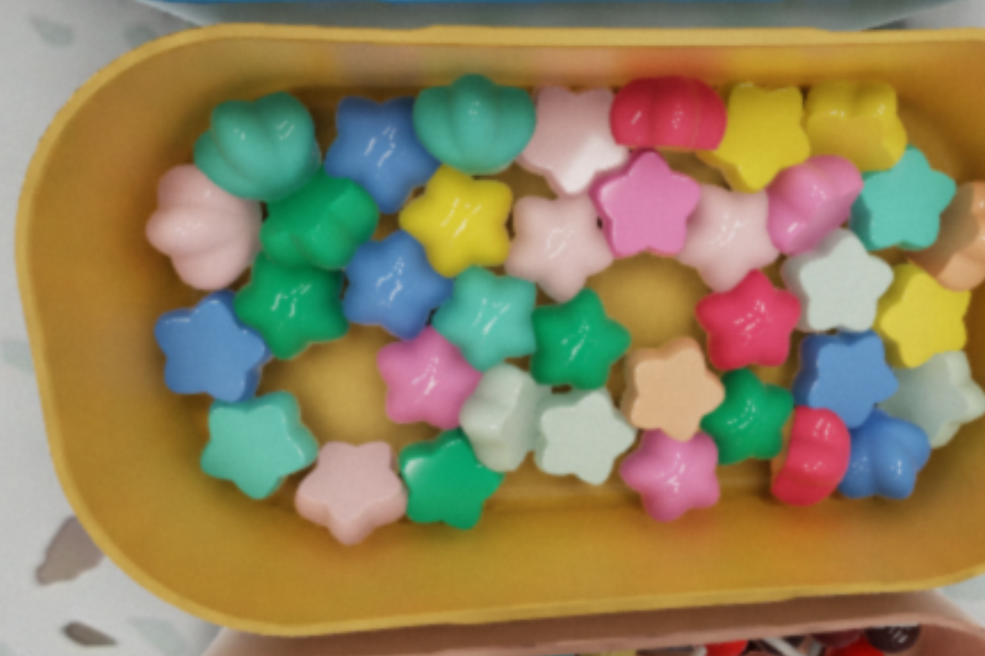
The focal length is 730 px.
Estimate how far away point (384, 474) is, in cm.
15.7
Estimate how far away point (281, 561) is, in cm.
14.6
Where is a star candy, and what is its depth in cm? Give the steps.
Position in the image: (404, 304)
Edges: (362, 323), (423, 247)
Size in the image = sqrt((423 - 362)**2 + (323 - 247)**2) = 97 px
True size ~ 2.0 cm
Distance from the camera = focal length * true size / size in the image = 730 * 2.0 / 97 = 15.1 cm
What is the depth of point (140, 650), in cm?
17.4
